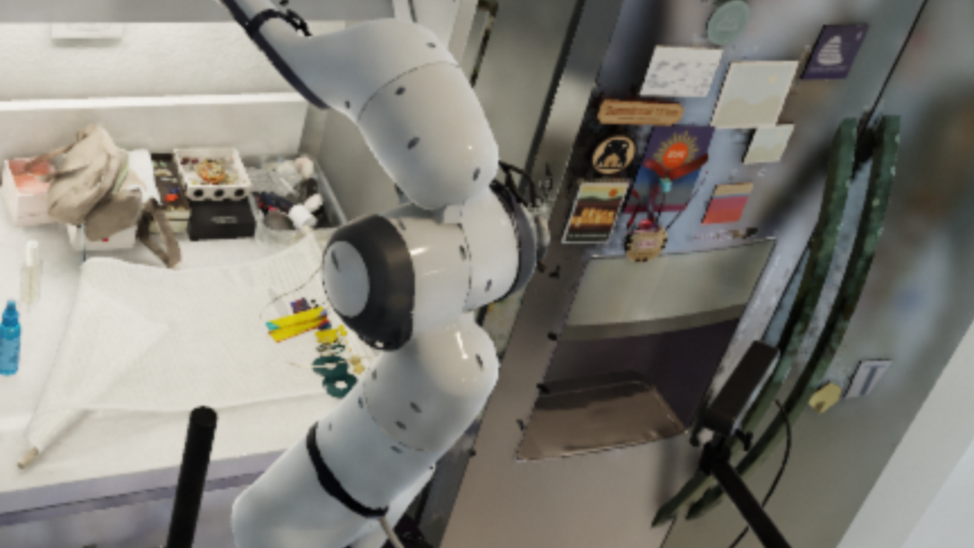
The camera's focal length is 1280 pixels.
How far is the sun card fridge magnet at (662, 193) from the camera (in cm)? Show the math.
Actual size ≈ 13.7 cm
Endpoints: (650, 231), (686, 124)
Size in pixels = √((686 − 650)² + (231 − 124)²) = 113 px
Distance from the camera = focal length × actual size / size in pixels = 1280 × 13.7 / 113 = 155.2 cm
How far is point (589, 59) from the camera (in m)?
1.466
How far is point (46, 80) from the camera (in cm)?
204.0
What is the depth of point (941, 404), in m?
2.287
